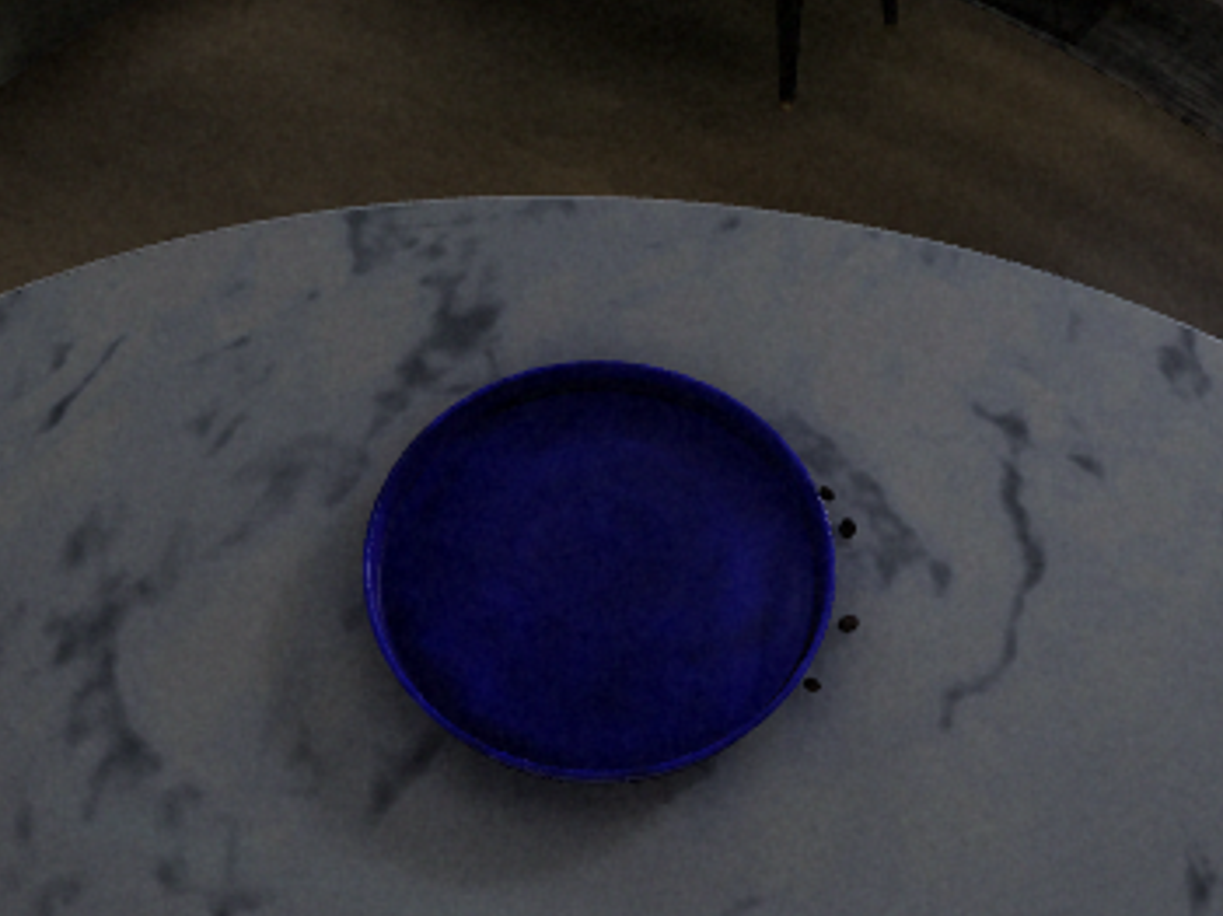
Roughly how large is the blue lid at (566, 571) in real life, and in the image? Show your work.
Physical size ~ 8.9 cm
Endpoints: (363, 571), (835, 571)
Apparent size = 835 - 363 = 472 px
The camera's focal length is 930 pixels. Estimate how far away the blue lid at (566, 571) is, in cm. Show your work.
Depth = focal length * physical size / apparent size = 930 * 8.9 / 472 = 17.5 cm
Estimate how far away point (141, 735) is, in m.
0.15
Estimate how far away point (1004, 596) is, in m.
0.18
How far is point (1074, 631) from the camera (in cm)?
17.8
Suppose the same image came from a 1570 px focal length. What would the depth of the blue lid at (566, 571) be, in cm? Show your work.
Depth = focal length * physical size / apparent size = 1570 * 8.9 / 472 = 29.6 cm
